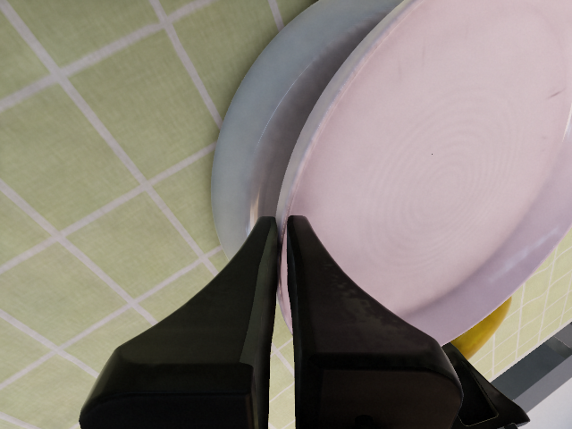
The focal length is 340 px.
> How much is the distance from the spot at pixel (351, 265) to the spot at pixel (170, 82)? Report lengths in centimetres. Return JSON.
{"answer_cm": 10.7}
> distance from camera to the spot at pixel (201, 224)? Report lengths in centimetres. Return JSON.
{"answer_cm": 16.2}
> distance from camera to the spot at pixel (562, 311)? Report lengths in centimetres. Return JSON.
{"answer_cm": 43.6}
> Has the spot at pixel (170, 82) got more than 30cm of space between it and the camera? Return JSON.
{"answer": false}
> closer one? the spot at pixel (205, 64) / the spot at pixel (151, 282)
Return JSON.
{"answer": "spot at pixel (205, 64)"}
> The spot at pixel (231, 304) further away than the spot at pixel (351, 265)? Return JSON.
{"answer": false}
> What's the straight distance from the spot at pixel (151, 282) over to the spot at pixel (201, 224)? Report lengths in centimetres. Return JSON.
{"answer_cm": 3.8}
